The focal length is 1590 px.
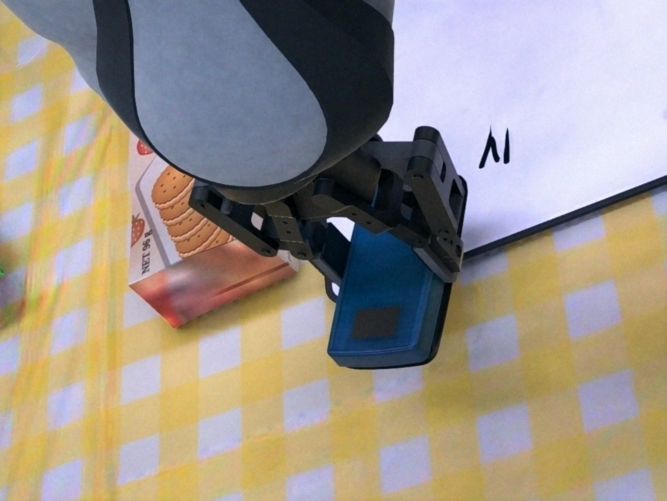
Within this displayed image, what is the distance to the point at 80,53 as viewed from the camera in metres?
0.640

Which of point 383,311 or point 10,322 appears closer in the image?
point 383,311

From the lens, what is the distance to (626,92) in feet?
2.825

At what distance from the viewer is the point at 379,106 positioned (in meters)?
0.534

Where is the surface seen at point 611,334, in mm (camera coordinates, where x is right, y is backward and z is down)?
(138, -791, 42)

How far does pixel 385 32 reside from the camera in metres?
0.532

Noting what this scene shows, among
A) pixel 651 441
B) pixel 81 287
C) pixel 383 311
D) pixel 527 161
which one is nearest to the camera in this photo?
pixel 651 441

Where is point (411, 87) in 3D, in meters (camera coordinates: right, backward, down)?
(0.047, -0.946, -0.097)

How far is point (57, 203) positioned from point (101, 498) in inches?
9.38

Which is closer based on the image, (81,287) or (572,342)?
(572,342)

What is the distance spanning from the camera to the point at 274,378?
0.886 m

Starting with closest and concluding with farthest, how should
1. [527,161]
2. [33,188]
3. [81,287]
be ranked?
[527,161]
[81,287]
[33,188]

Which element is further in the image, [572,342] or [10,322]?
[10,322]

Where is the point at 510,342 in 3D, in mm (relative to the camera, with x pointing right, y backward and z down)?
(91, -819, 47)

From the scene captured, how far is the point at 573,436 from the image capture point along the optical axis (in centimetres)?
77.2

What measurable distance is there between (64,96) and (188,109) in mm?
620

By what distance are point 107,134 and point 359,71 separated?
0.578m

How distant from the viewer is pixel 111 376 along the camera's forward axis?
951 mm

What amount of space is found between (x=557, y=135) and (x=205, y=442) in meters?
0.258

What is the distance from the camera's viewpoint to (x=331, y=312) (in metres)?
0.891

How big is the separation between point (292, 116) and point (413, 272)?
0.298 m

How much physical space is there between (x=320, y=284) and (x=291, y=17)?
1.381 ft

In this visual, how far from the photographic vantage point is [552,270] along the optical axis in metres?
0.830
